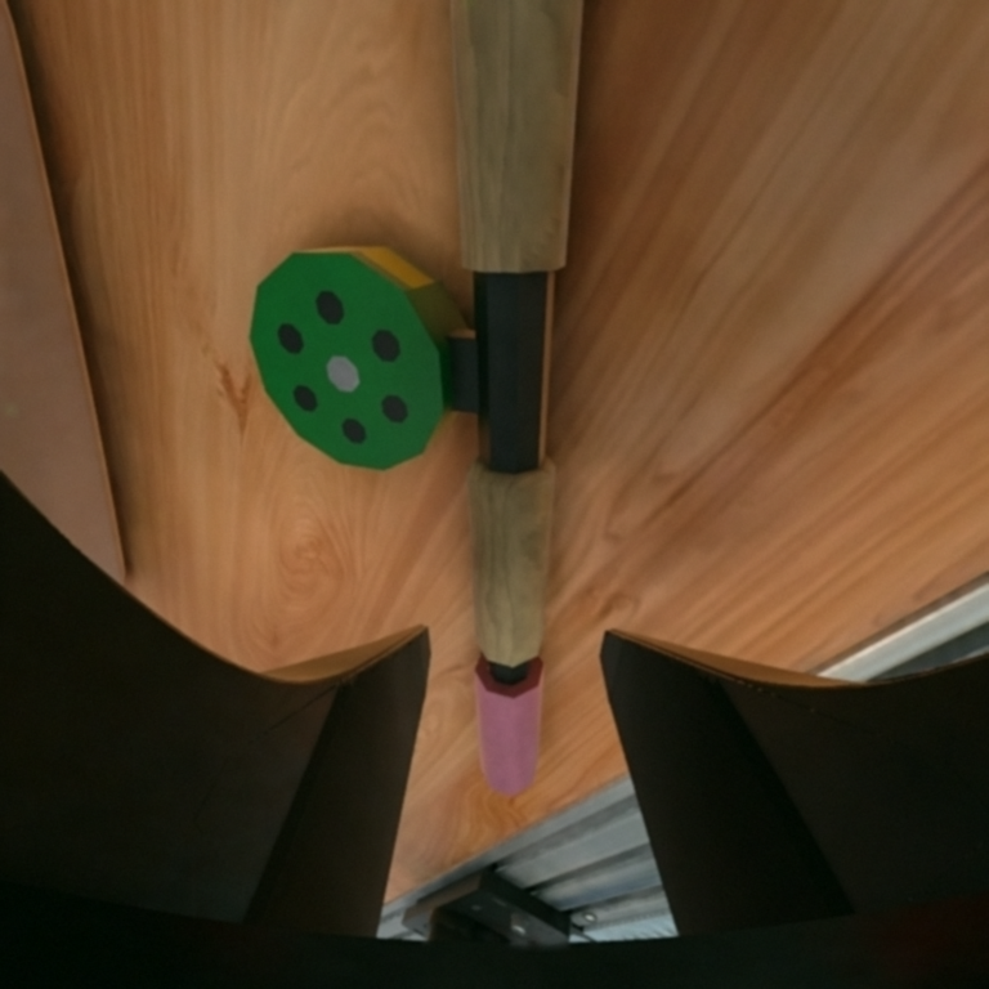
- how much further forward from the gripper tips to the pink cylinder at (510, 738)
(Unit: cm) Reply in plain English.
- Ignoring sideways offset, the pink cylinder at (510, 738) is ahead of the fingertips along the approach axis by 1 centimeter.
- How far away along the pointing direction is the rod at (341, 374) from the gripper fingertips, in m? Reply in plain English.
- The forward offset of the rod at (341, 374) from the gripper's fingertips along the approach axis is 0.02 meters.
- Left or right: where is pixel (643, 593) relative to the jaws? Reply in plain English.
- Pixel (643, 593) is positioned to the gripper's right.
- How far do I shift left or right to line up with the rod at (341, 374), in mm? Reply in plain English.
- The horizontal offset in the image from the tool tip to the rod at (341, 374) is 43 millimeters left.
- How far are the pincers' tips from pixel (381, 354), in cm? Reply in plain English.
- Right now, pixel (381, 354) is 8 centimeters from the gripper tips.
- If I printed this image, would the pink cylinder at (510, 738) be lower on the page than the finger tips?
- Yes.
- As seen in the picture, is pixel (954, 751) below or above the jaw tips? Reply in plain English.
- In the picture, pixel (954, 751) is below the jaw tips.
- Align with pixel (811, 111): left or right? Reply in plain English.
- Compared with the jaws, pixel (811, 111) is off to the right.
